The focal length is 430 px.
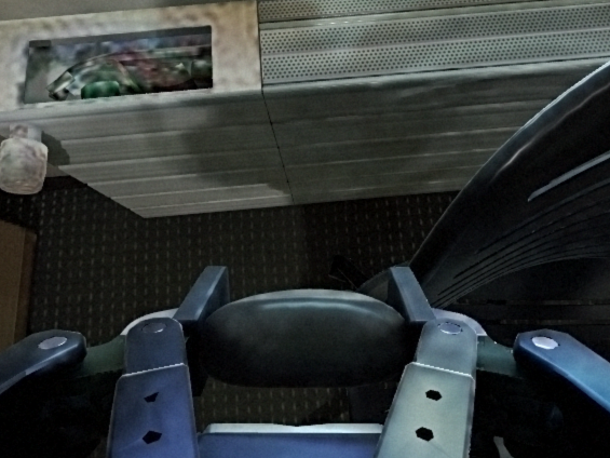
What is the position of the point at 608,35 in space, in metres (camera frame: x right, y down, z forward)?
(0.332, -0.212, 0.449)

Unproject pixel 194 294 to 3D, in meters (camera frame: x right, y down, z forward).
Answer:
(-0.030, 0.018, 0.121)

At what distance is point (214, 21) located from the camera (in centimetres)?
47.5

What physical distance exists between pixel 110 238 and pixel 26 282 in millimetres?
200

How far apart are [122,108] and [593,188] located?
0.44 meters

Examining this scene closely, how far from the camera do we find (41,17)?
0.49 meters

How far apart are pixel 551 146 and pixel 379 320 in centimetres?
10.2

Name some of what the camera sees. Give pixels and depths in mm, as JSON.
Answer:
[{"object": "whitish rounded cylinder", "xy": [27, 173], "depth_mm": 468}]

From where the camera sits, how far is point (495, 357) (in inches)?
3.77

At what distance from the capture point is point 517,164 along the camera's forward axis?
153 millimetres

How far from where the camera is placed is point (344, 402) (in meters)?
0.95

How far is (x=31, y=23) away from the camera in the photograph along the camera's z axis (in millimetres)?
486

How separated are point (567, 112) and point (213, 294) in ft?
0.44

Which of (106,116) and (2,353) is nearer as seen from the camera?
(2,353)

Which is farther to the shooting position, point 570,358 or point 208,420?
point 208,420

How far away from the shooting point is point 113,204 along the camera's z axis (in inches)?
42.17

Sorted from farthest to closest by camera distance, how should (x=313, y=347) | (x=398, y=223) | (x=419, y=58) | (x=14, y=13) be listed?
1. (x=398, y=223)
2. (x=14, y=13)
3. (x=419, y=58)
4. (x=313, y=347)

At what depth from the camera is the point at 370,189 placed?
2.693 ft
